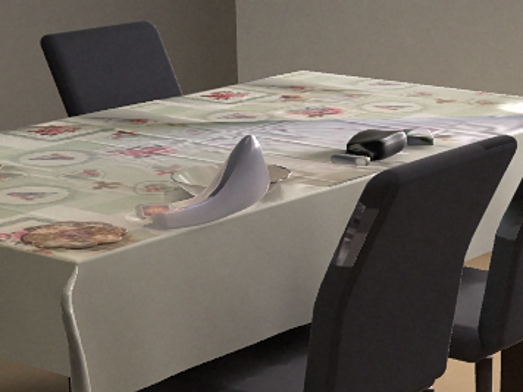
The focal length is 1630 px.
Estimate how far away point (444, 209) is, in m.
2.905
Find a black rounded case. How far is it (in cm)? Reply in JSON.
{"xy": [375, 146], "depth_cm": 336.3}
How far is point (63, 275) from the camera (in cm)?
266.8
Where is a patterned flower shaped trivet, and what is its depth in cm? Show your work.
Pixel: (53, 232)
Edges: (22, 234), (123, 234)
Size in pixels = 123 - 22 = 101 px
True size ~ 17.4 cm
Distance = focal length * true size / size in pixels = 1630 * 17.4 / 101 = 280.8 cm
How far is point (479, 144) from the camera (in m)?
2.901
